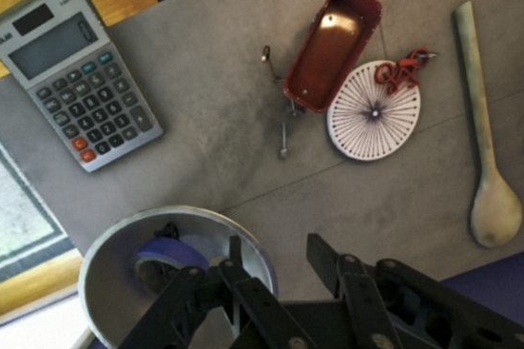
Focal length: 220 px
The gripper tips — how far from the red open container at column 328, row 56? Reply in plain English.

0.189 m from the fingertips.

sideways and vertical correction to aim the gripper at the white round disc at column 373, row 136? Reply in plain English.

Just 0.135 m to the right and 0.082 m up.

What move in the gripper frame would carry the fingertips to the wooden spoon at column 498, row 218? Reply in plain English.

The hand-frame displacement from the fingertips to the wooden spoon at column 498, row 218 is 0.328 m to the right, 0.022 m down and 0.107 m forward.

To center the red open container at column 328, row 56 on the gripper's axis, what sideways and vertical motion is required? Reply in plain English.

In the gripper's frame, pointing the fingers straight at the red open container at column 328, row 56 calls for a shift of 0.066 m to the right and 0.155 m up.

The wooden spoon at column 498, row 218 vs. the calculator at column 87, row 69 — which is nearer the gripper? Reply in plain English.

The calculator is nearer.

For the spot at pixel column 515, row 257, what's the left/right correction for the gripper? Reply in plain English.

Something like 0.393 m to the right.

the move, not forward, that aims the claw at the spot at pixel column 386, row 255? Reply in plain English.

You'd go 0.187 m to the right and 0.076 m down.

